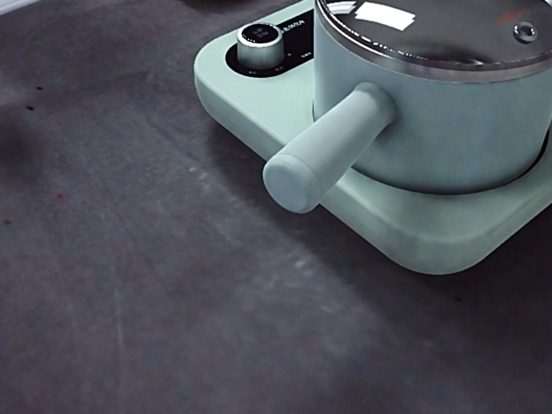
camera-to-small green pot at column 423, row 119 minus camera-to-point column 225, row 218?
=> -4.0 in
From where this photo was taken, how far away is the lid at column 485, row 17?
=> 14.9 in
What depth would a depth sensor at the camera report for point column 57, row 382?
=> 16.1 in
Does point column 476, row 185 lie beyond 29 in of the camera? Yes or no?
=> no
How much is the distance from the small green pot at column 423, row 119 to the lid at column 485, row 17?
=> 2.5 in
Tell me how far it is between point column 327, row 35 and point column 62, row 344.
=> 9.0 in
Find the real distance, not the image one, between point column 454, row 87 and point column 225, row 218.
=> 7.4 in
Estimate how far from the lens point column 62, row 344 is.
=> 16.8 in
